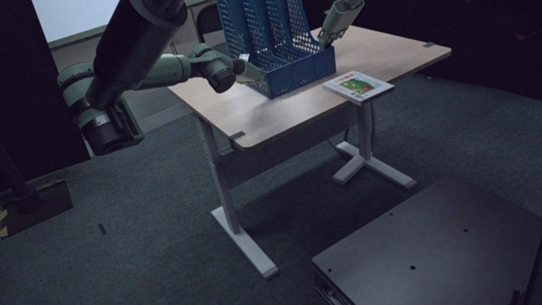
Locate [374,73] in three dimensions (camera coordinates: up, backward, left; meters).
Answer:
(0.250, -1.272, -0.324)

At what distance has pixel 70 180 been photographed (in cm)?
227.3

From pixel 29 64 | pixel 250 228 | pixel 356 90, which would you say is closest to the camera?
pixel 356 90

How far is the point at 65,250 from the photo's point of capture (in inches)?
70.26

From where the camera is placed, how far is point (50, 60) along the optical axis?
1.913 m

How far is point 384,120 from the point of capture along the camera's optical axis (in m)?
2.246

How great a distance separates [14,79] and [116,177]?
68.0cm

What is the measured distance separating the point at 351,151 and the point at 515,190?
71.3 centimetres

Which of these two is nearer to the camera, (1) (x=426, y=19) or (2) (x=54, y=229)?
(2) (x=54, y=229)

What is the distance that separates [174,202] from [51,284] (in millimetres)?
602

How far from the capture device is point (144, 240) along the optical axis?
1757 millimetres

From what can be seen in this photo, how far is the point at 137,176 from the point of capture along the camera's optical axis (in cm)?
219.1

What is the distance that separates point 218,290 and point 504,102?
70.96 inches

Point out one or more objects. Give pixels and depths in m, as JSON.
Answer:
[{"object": "white picture book", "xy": [364, 90], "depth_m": 1.149}]

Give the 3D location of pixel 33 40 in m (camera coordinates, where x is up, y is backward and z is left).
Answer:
(0.510, -1.849, 1.086)

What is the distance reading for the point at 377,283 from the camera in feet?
3.081

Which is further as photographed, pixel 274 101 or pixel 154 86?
pixel 274 101

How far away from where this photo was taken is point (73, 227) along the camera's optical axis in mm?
1916
